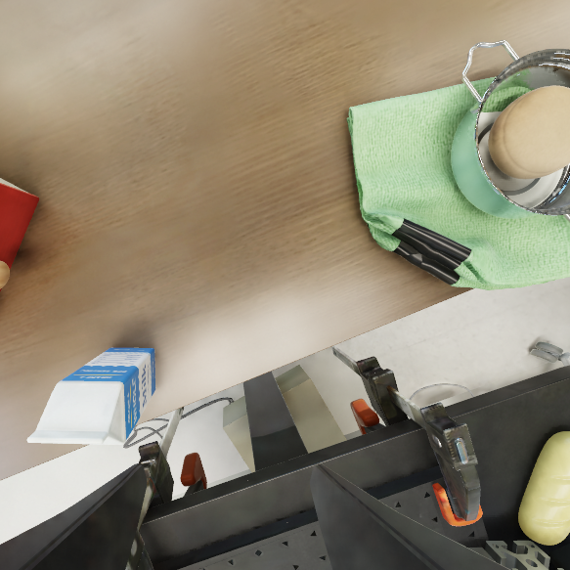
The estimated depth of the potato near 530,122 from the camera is 232 mm.
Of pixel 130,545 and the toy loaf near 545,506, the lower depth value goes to pixel 130,545.
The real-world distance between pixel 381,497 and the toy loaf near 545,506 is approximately 131 mm.
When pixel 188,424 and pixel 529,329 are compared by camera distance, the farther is pixel 529,329.
